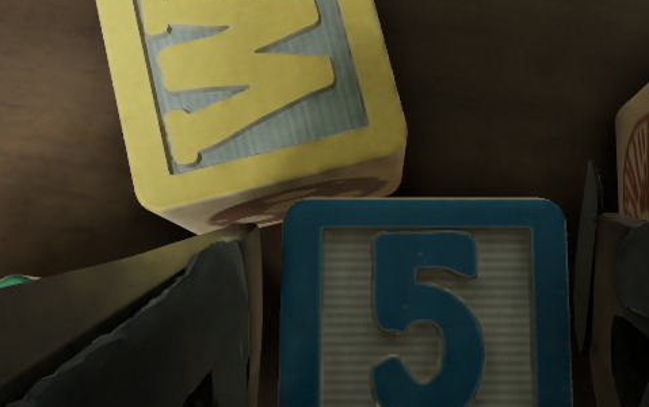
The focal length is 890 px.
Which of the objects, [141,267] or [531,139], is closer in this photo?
[141,267]

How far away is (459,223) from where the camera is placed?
0.311 feet

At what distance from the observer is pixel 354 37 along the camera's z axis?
98 millimetres

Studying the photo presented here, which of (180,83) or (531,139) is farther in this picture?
(531,139)

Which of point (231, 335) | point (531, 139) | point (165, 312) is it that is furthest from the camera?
point (531, 139)

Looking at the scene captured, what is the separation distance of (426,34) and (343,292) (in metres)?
0.050

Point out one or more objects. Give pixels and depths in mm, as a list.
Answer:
- yellow block (244, 40): 99 mm

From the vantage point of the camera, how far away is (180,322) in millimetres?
63

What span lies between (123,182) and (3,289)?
6.9cm

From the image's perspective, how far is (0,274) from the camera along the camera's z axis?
0.421ft

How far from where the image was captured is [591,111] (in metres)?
0.126

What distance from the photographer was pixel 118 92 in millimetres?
99

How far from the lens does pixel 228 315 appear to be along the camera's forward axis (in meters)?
0.078

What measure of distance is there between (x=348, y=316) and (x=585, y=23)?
62mm

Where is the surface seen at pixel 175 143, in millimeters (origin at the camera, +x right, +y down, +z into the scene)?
(-16, -7, 98)

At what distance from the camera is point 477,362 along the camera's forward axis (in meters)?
0.093

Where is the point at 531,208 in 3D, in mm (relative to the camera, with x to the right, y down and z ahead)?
(22, 1, 94)

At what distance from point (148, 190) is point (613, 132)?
6.7 centimetres
